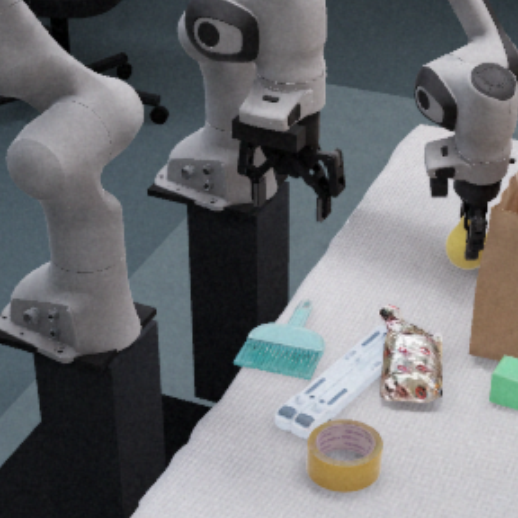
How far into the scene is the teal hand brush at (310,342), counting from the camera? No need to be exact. 2.1 metres, roughly.
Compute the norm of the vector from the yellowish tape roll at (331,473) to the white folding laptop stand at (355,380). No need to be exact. Just about 0.2 metres.
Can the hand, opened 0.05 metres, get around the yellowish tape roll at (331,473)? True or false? False.
